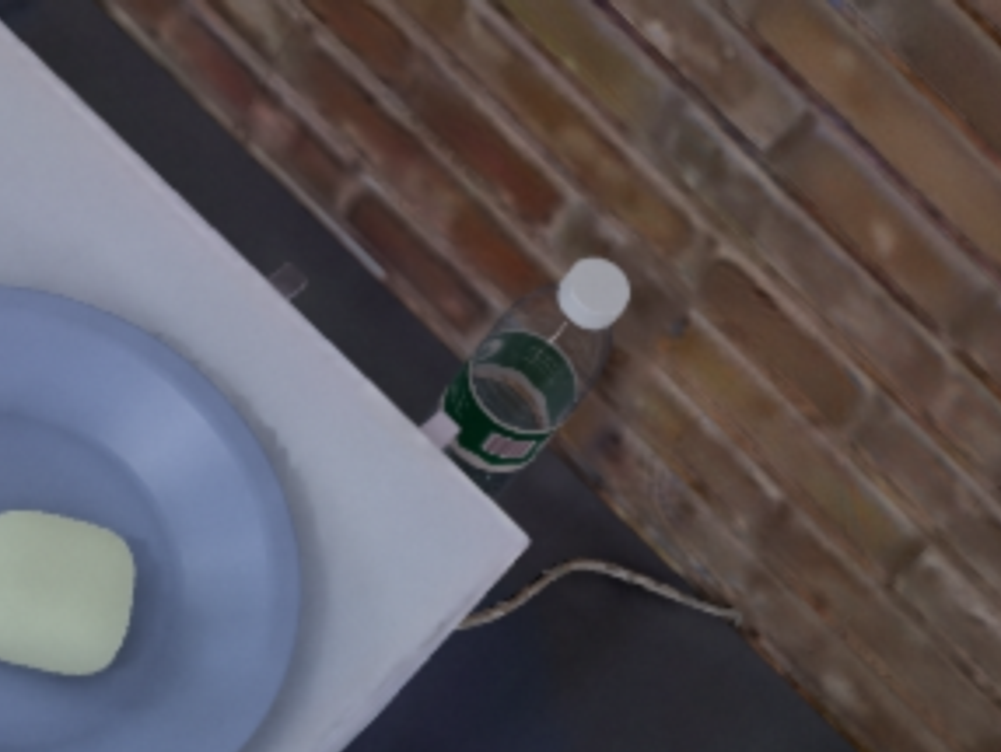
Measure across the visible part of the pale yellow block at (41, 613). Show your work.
True span: about 6.8 cm
Edges: (30, 667), (63, 518)
Span in pixels = sqrt((63 - 30)^2 + (667 - 518)^2) = 153 px
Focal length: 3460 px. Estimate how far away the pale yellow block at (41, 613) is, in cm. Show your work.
Distance from the camera = focal length * true span / span in pixels = 3460 * 6.8 / 153 = 153.8 cm
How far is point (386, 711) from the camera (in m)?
1.896
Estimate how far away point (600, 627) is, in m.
1.958
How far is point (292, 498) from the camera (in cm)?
162.8
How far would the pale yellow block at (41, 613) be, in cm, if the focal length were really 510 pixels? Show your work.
Distance from the camera = focal length * true span / span in pixels = 510 * 6.8 / 153 = 22.7 cm
